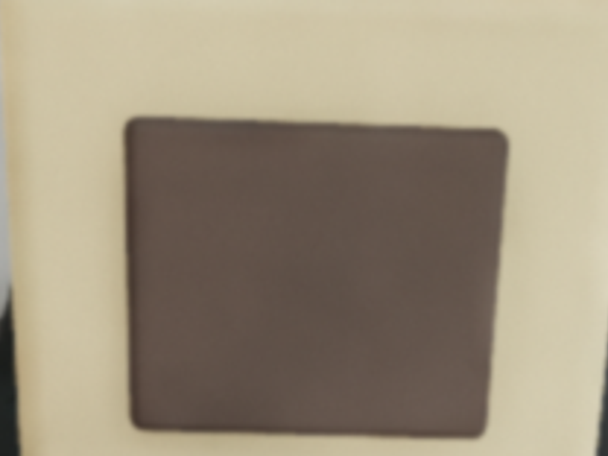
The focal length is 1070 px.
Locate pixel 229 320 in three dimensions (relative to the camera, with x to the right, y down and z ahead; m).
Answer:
(-0.009, 0.011, 0.131)

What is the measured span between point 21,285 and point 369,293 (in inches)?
1.69

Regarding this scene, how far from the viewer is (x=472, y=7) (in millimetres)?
126

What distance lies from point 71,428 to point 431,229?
2.05 inches

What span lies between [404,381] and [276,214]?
0.026 m

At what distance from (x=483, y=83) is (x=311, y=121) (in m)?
0.021

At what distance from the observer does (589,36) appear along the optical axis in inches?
4.97

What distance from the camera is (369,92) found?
0.419 ft

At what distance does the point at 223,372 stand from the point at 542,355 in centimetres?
4.0

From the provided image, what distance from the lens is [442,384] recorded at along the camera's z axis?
13.2 centimetres

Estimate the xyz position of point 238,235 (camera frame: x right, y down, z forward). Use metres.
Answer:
(-0.008, 0.001, 0.129)

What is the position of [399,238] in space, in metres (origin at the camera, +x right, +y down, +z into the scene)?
(0.011, 0.001, 0.129)

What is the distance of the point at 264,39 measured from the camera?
0.127 meters

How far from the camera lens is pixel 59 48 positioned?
0.127 m

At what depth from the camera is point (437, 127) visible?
0.421 feet

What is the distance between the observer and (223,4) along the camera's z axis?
127 mm

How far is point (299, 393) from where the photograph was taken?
0.133m
